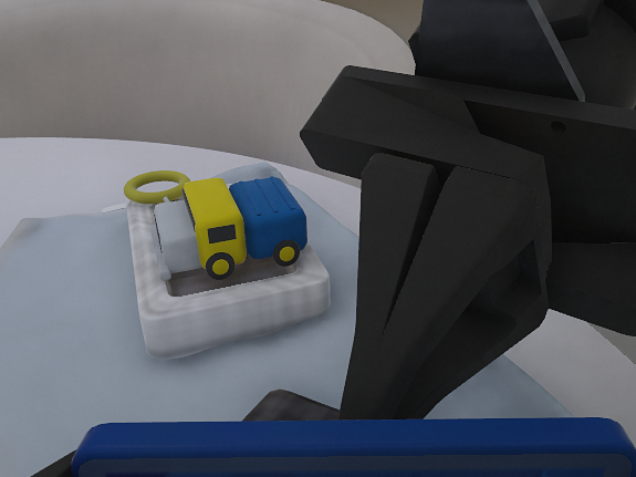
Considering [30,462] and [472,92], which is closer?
[472,92]

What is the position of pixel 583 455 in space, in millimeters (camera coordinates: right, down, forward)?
(42, 34, 92)

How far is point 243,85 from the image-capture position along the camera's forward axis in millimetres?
1020

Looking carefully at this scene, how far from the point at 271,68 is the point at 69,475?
0.953 metres

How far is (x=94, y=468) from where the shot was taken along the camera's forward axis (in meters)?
0.097

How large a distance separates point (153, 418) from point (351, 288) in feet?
0.324

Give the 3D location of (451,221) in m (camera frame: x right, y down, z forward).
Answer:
(0.032, -0.004, 0.137)

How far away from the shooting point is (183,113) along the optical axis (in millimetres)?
1020

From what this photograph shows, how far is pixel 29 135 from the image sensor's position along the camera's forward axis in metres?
0.928

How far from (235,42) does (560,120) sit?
38.18 inches

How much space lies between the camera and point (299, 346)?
235mm

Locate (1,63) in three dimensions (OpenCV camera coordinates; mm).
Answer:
(-469, -261, 894)

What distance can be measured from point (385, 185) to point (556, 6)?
0.231ft

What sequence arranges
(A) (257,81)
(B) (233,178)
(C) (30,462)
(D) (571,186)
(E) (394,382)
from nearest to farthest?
(E) (394,382), (D) (571,186), (C) (30,462), (B) (233,178), (A) (257,81)

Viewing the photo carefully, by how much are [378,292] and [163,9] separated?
1021mm

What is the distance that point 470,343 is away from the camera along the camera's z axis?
0.168 meters

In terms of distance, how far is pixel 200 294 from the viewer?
0.238 metres

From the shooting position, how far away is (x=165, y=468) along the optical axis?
97 millimetres

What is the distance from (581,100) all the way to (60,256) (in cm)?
26.3

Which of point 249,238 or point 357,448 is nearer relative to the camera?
point 357,448

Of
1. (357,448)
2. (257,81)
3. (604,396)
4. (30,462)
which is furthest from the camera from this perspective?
(257,81)

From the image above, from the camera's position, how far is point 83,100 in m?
0.979

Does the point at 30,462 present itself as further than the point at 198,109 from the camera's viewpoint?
No
